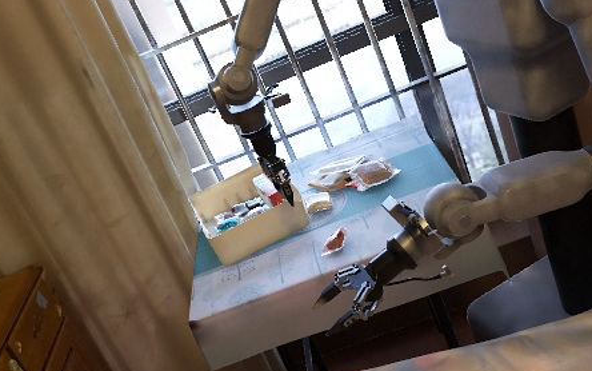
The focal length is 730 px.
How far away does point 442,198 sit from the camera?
4.055ft

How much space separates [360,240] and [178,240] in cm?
61.1

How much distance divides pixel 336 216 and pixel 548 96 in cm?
55.6

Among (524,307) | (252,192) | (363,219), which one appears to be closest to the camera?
(363,219)

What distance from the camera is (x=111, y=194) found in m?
1.984

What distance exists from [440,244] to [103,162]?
1048mm

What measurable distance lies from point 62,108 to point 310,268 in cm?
79.3

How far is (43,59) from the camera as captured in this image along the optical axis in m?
1.827

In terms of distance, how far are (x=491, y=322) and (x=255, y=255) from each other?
2.055 ft

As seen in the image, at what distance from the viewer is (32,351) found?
186.7cm

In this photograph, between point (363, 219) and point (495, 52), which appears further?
point (363, 219)

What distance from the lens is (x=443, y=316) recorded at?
181.2cm

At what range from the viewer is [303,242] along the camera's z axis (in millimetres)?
1721

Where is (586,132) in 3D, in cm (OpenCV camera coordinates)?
(79.2, -14.3, 205.2)

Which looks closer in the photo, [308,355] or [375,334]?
[308,355]

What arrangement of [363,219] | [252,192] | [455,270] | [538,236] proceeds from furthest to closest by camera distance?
[538,236] > [252,192] > [363,219] > [455,270]

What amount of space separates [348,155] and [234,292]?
0.608 m

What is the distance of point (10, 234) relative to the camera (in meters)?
2.029

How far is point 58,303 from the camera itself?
209.7 centimetres

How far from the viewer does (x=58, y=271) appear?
2.093 metres

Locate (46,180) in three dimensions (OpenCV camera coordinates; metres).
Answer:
(-0.687, -0.013, 1.981)

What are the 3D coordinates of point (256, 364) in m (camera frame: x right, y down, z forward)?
(-0.121, 0.550, 2.232)

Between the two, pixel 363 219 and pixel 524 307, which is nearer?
pixel 363 219
